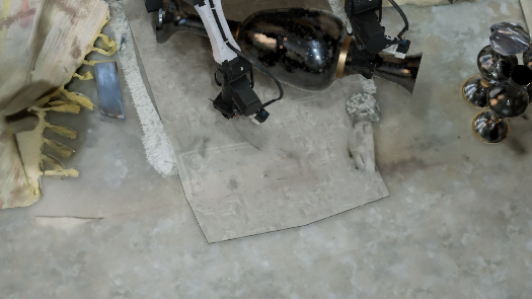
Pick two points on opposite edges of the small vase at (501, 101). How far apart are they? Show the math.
Physical size: about 10.6 cm
Endpoints: (487, 91), (520, 115)
Size in pixels = sqrt((520 - 487)^2 + (115 - 91)^2) = 41 px
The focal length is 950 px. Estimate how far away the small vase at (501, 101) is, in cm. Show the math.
Depth = focal length * physical size / size in pixels = 950 * 10.6 / 41 = 245.6 cm
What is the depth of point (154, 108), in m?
2.724
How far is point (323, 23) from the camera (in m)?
2.568
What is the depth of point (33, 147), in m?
2.683
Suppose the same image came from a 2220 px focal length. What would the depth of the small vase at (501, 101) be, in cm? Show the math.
Depth = focal length * physical size / size in pixels = 2220 * 10.6 / 41 = 574.0 cm
